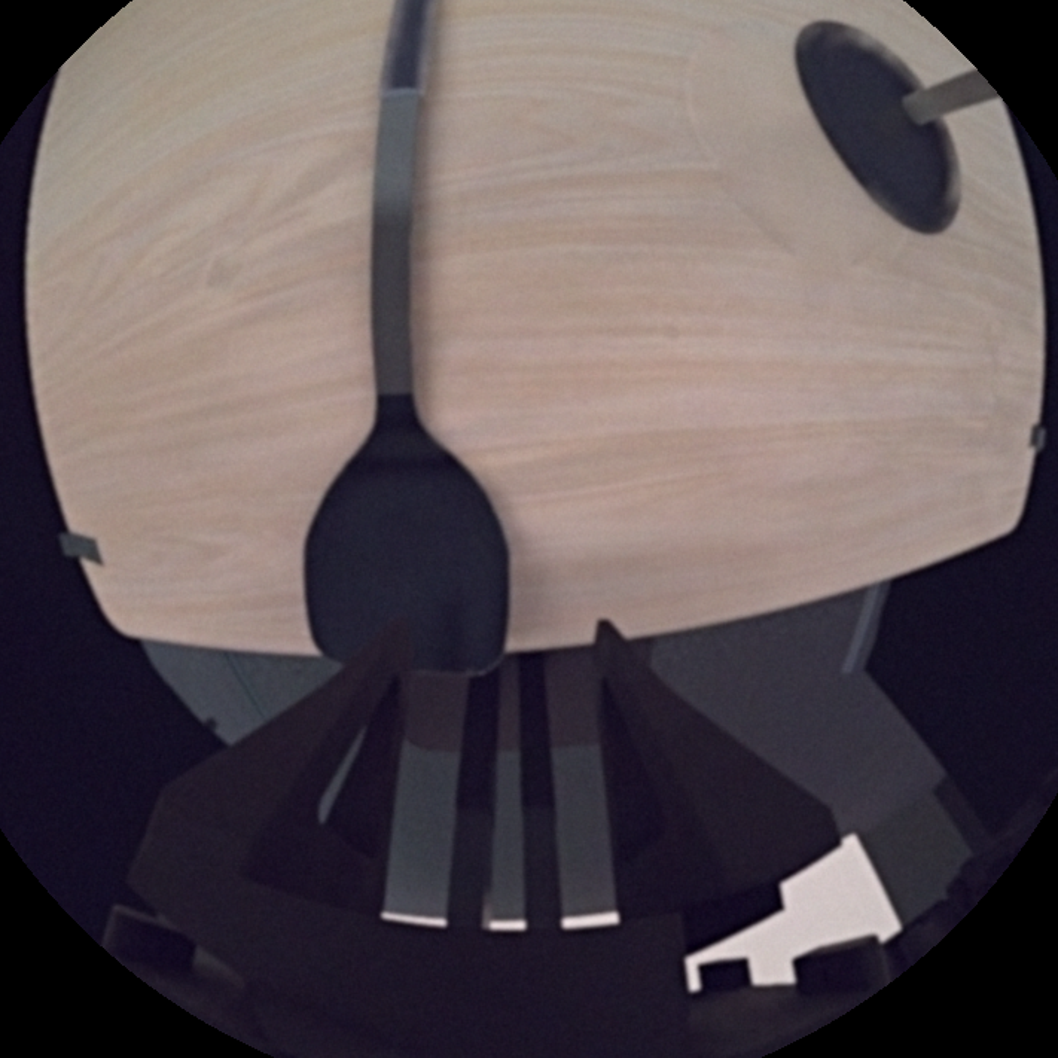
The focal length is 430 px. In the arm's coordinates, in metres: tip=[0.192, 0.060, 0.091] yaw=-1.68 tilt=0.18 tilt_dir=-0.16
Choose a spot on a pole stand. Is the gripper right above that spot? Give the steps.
Pole stand: pixel (918, 213)
Where the gripper would land: (506, 515)
Error right in the picture ≈ 0.226 m
Error up in the picture ≈ 0.174 m
Picture right, in the arm's axes = (cos(yaw), sin(yaw)) = (cos(-1.68), sin(-1.68)) = (-0.109, -0.994)
Picture up, in the arm's axes = (-sin(yaw), cos(yaw)) = (0.994, -0.109)
Move = error right × picture right + error up × picture up = 0.226 × (-0.109, -0.994) + 0.174 × (0.994, -0.109) = (0.148, -0.244) m
Goal = tip + move = (0.192, 0.060) + (0.148, -0.244) = (0.340, -0.184) m
Distance to move = √(0.148² + (-0.244)²) = 0.285 m
Lined up (within 0.02 m)? 0.285 ≥ 0.02, so no
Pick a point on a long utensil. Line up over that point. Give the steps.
Long utensil: pixel (436, 570)
Where the gripper would land: (506, 515)
Error right in the picture ≈ -0.030 m
Error up in the picture ≈ -0.018 m
Picture right, in the arm's axes = (cos(yaw), sin(yaw)) = (cos(-1.68), sin(-1.68)) = (-0.109, -0.994)
Picture up, in the arm's axes = (-sin(yaw), cos(yaw)) = (0.994, -0.109)
Move = error right × picture right + error up × picture up = -0.030 × (-0.109, -0.994) + (-0.018) × (0.994, -0.109) = (-0.015, 0.032) m
Goal = tip + move = (0.192, 0.060) + (-0.015, 0.032) = (0.177, 0.092) m
Distance to move = √((-0.015)² + 0.032²) = 0.035 m
Already lined up (within 0.02 m)? 0.035 ≥ 0.02, so no
